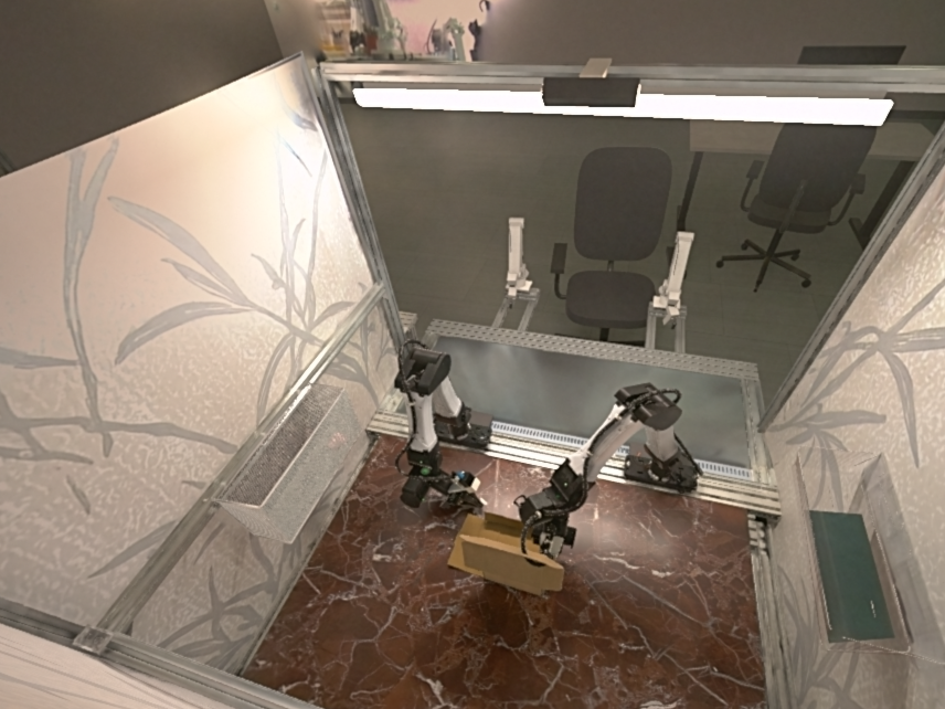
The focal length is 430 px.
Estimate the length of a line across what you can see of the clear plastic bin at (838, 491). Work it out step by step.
Physical span ~ 36.8 cm
Edges: (814, 447), (885, 654)
Span in the image = sqrt((885 - 814)**2 + (654 - 447)**2) = 219 px
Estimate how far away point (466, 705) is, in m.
0.91
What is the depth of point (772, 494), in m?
1.20
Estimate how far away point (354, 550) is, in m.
1.15
